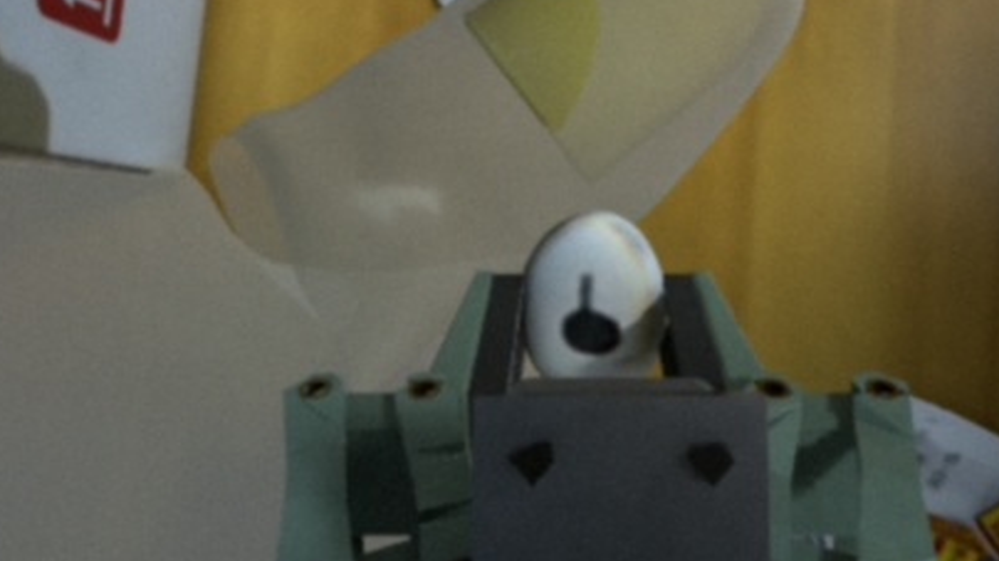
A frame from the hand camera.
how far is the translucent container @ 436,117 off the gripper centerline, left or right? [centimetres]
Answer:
That's 4.8 centimetres to the left.
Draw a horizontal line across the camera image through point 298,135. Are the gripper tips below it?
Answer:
Yes.
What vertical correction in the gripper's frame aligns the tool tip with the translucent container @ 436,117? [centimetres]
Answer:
Move 3.4 centimetres up.
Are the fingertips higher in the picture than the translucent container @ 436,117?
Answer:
No.
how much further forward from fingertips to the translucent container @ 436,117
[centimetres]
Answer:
Something like 6.3 centimetres.
